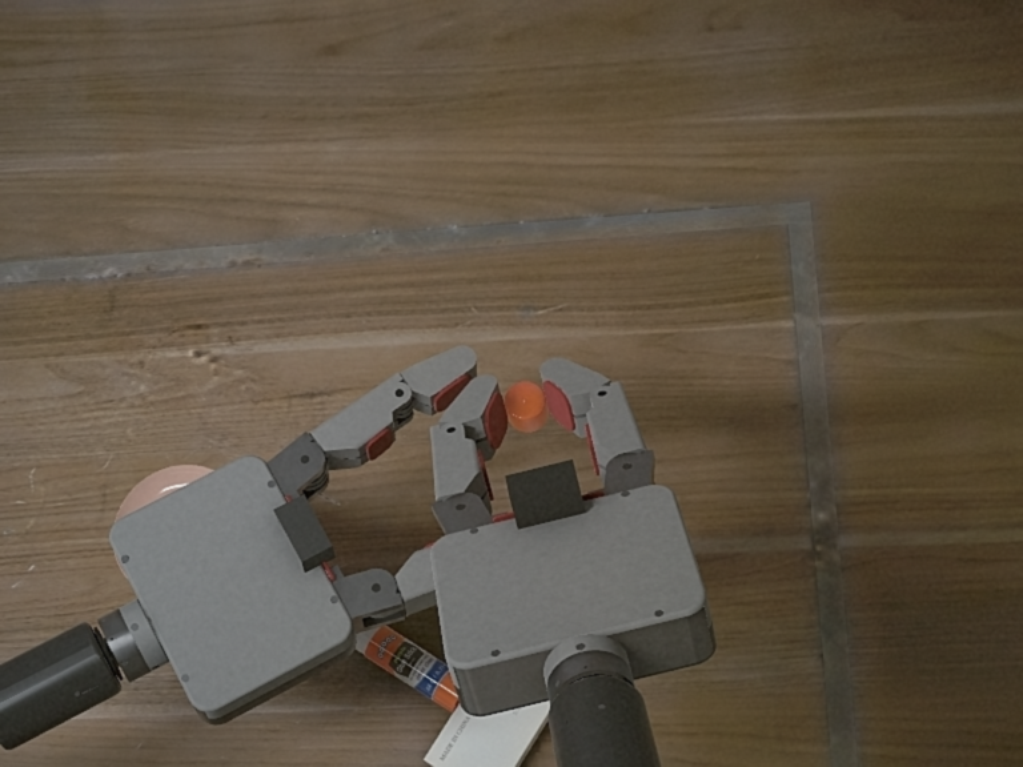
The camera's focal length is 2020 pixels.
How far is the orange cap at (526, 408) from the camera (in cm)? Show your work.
Real span ≈ 3.4 cm
Edges: (519, 382), (533, 431)
Apparent span = √((533 − 519)² + (431 − 382)²) = 51 px
Distance from the camera = focal length × real span / apparent span = 2020 × 3.4 / 51 = 134.7 cm
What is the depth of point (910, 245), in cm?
154.7
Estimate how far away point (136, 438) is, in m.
1.558
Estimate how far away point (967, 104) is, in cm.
158.0
